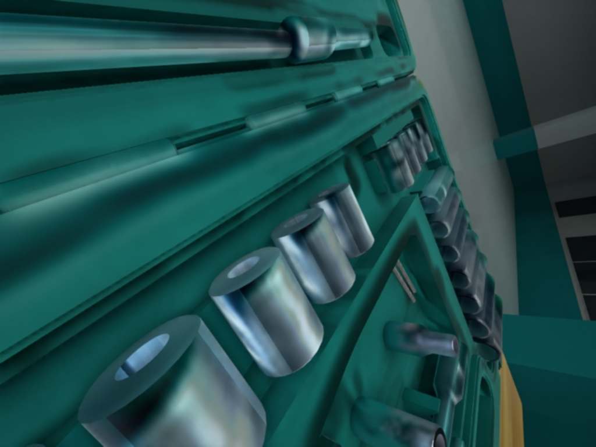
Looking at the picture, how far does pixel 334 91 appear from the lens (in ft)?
0.249

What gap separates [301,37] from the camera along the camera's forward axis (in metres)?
0.067

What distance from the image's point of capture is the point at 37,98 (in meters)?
0.030

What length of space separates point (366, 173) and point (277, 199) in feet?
0.179

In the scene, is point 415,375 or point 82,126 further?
point 415,375

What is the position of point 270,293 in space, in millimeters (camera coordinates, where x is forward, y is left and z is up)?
(43, 5, -12)

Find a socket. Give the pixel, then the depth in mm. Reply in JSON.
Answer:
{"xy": [269, 327], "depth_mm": 43}

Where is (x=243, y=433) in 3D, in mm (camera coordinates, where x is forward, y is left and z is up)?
(35, 8, -30)

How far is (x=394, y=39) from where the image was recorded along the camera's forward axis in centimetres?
14.1

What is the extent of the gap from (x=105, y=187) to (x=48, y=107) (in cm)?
1.1

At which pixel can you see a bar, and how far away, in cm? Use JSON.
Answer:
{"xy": [318, 42], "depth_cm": 7.0}

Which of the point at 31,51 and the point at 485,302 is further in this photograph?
the point at 485,302

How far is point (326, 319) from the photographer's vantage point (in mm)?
69

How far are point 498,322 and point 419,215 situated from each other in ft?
0.356

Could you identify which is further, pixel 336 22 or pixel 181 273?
pixel 336 22

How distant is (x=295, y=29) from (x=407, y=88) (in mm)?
84

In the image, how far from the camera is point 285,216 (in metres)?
0.070

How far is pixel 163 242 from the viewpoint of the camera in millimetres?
36

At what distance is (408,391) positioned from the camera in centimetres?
10.4
